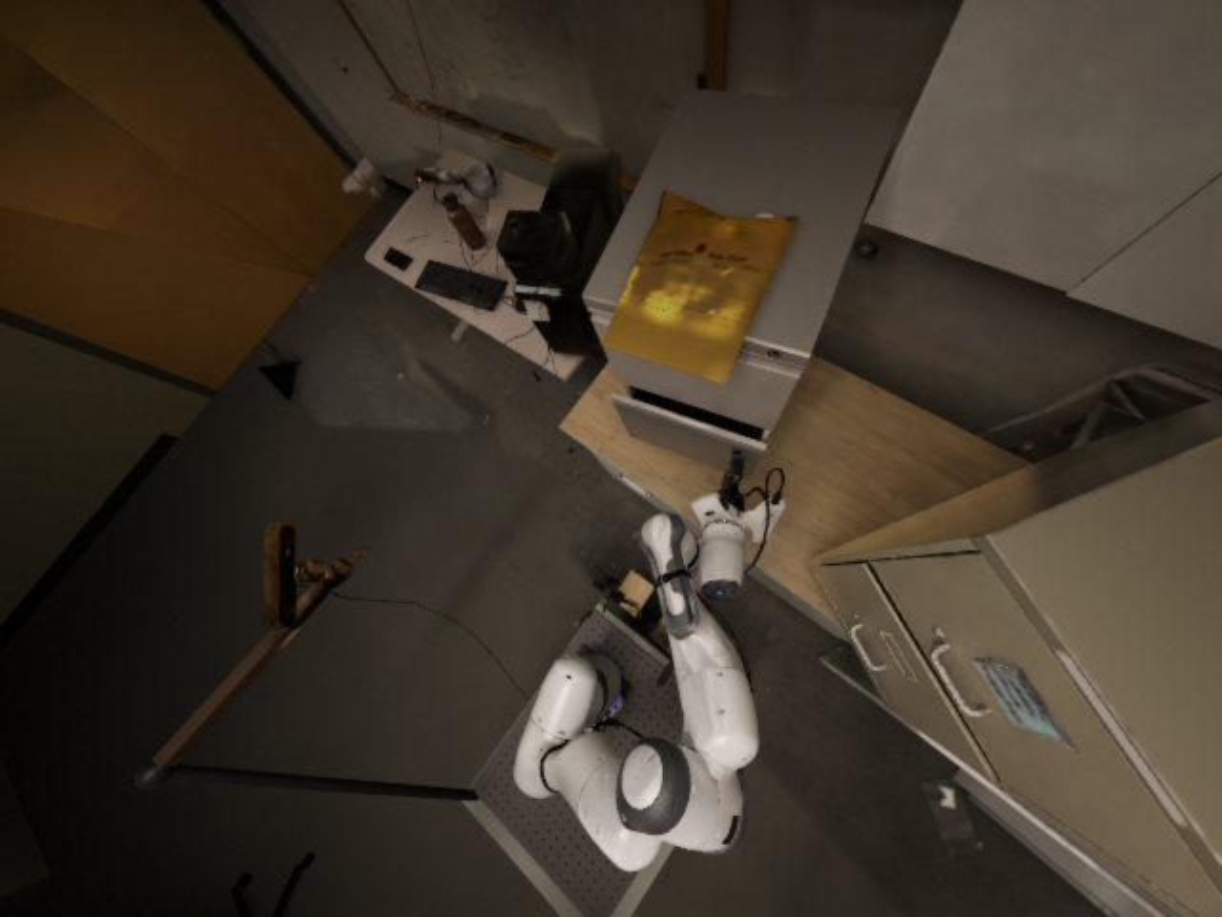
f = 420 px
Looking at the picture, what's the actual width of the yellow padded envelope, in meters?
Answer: 0.216
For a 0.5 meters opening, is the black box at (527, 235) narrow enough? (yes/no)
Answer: yes
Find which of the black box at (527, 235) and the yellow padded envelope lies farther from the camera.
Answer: black box
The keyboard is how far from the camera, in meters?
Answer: 1.911
